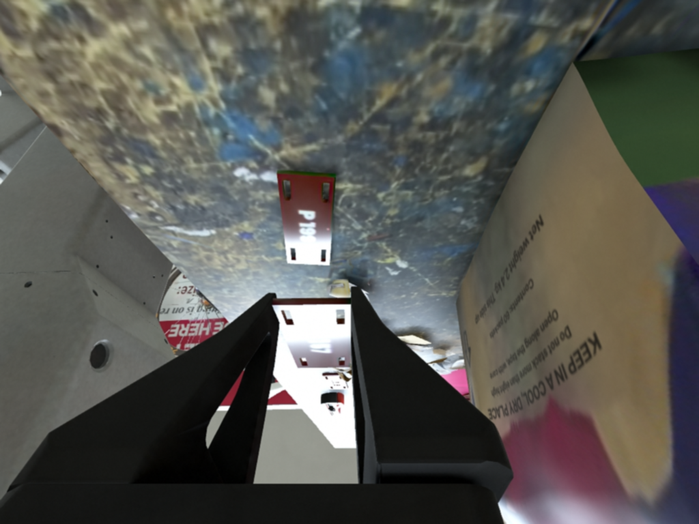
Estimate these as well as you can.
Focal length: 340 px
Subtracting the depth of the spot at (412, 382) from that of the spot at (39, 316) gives 27.3 cm.
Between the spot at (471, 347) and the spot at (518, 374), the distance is 7.0 cm.
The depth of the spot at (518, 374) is 16.7 cm.
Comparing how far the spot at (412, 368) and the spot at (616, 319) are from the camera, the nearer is the spot at (412, 368).
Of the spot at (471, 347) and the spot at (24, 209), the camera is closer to the spot at (471, 347).
